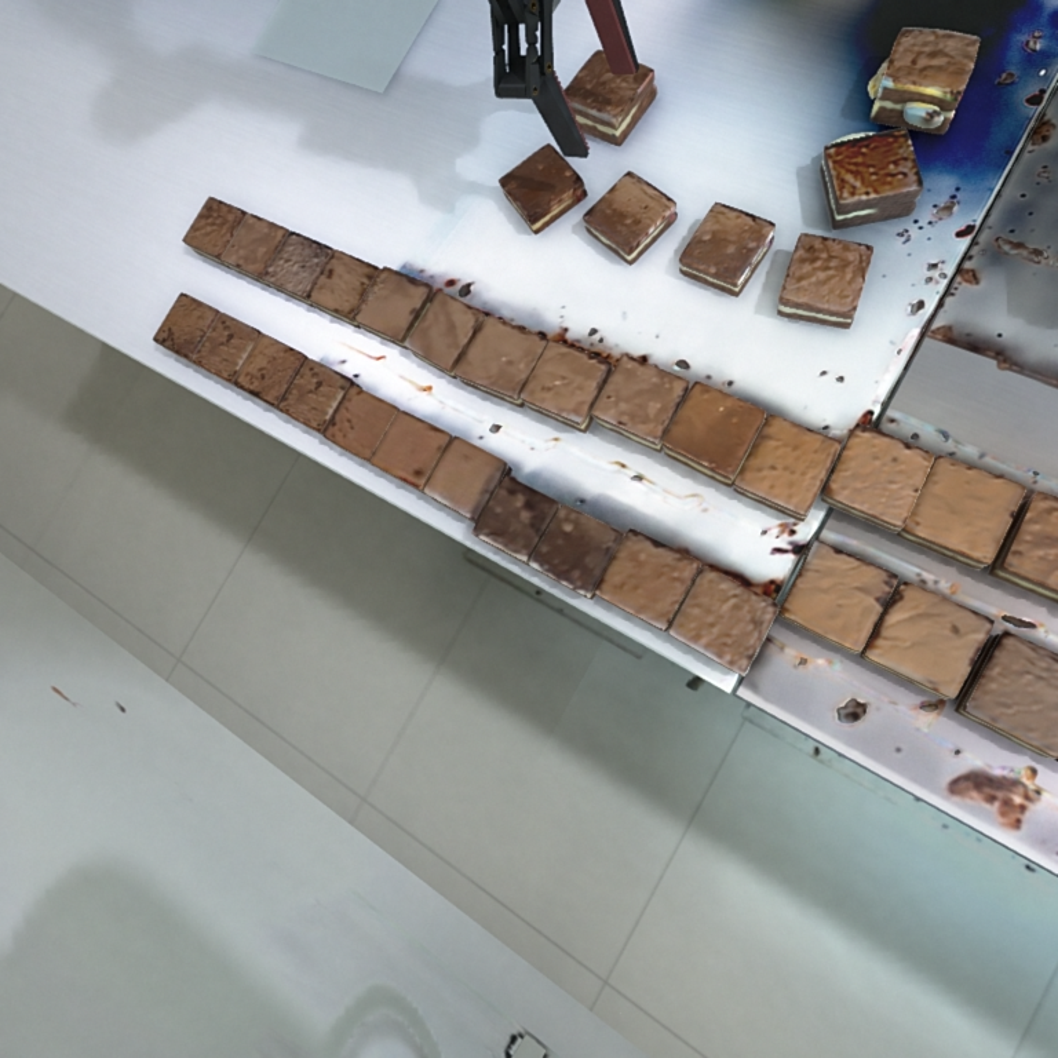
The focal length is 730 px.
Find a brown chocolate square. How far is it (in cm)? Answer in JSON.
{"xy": [869, 183], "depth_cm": 53.6}
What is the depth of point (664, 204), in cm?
59.0
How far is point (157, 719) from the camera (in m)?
1.453
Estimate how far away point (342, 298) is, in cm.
65.7
